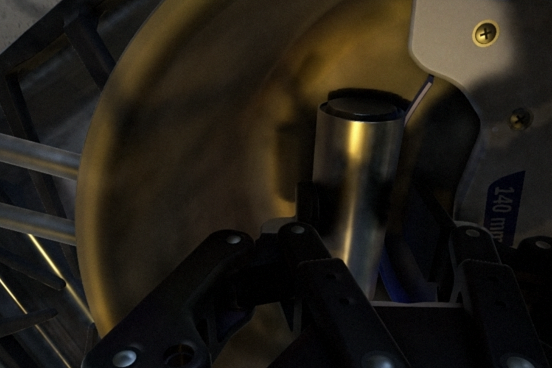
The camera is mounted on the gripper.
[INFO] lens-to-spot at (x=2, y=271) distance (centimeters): 37.4
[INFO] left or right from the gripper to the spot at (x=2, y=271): left
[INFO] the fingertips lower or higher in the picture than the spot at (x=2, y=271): higher
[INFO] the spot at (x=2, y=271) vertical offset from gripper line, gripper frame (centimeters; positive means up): -14.0
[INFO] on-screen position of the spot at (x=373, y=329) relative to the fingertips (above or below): below
